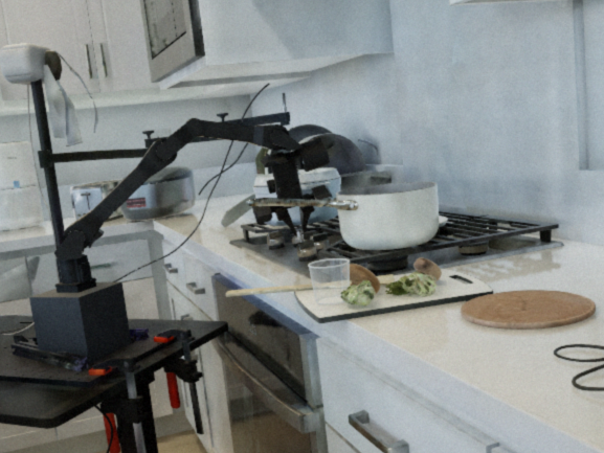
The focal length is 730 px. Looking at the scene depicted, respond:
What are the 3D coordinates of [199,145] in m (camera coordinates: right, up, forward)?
(-0.505, 0.396, 3.617)

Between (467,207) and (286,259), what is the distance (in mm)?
555

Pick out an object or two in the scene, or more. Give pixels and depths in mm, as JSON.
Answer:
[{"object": "brown round trivet", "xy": [493, 311], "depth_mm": 1040}, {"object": "air purifier", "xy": [14, 179], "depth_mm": 3050}, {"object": "white saucepan", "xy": [405, 204], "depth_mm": 1364}]

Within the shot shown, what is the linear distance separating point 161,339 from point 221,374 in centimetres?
59.3

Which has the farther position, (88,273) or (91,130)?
(91,130)

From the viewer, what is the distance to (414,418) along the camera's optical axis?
38.43 inches

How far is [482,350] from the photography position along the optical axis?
2.954ft

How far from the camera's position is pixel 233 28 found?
6.546 feet

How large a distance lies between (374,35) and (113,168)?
1.765 meters

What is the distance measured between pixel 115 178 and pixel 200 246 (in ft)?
5.100

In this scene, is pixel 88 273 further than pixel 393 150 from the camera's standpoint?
No

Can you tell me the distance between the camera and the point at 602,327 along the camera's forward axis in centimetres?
94.0

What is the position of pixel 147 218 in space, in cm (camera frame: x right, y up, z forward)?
(-60.4, 3.2, 285.4)

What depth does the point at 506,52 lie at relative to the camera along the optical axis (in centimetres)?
166.9

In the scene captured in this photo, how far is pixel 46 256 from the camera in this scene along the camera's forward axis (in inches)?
110.48

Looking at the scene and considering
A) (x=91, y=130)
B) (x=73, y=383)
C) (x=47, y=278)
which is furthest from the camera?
(x=91, y=130)

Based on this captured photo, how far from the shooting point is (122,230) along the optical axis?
2.866m

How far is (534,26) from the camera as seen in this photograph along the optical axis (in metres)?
1.567
